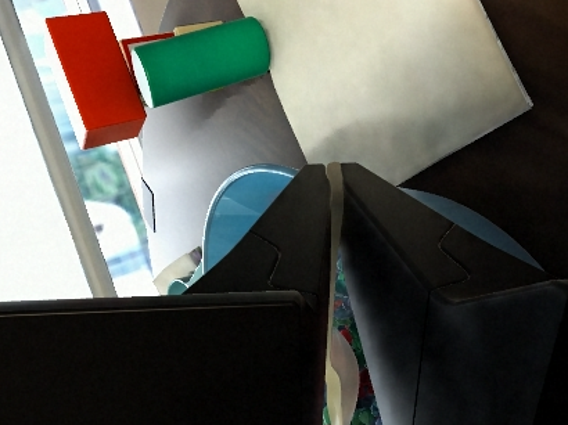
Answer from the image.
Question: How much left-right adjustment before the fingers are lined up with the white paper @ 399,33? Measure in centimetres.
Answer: right by 3.4 centimetres

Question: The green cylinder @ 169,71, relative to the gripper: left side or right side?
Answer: left

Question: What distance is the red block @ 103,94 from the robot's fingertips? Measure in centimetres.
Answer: ~18.8 centimetres

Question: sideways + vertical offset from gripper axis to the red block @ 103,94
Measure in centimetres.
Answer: left by 9.2 centimetres / down by 3.6 centimetres

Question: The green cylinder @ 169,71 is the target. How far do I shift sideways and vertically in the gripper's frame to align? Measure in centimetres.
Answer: left by 5.7 centimetres / down by 2.1 centimetres

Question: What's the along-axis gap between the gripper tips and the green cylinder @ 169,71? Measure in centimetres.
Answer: ~14.8 centimetres

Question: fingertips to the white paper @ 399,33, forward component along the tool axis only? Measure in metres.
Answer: ~0.097 metres

